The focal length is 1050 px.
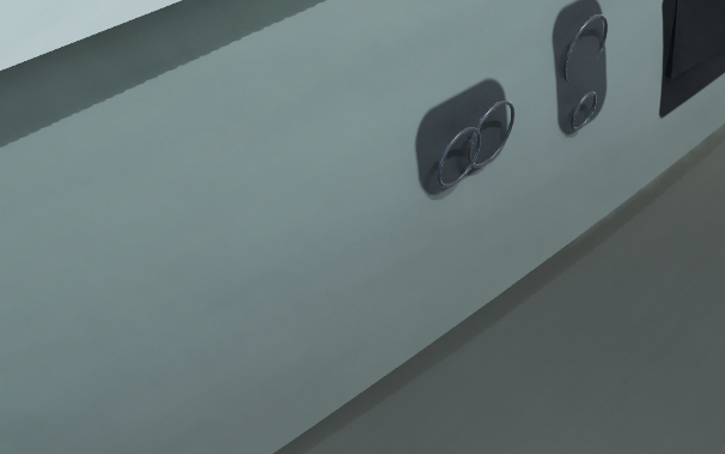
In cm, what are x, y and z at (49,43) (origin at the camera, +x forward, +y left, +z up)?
(14.5, 4.3, 2.5)

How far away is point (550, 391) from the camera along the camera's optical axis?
15.55 inches

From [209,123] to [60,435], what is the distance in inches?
2.27

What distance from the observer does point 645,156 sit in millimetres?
299

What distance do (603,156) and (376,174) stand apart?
9.0 cm

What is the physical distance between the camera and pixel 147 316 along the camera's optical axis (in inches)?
7.28

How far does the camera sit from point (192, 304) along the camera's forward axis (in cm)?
19.1

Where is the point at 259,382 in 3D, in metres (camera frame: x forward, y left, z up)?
(0.213, 0.020, -0.031)

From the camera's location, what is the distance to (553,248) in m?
0.279

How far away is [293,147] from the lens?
0.197 metres

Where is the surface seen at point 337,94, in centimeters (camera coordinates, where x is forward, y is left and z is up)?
(20.2, 0.5, 2.6)

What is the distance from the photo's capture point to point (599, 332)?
0.408 meters

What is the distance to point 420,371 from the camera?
288 mm

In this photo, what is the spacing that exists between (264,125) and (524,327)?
16.9 cm

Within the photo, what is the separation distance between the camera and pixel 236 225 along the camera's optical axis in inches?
7.57
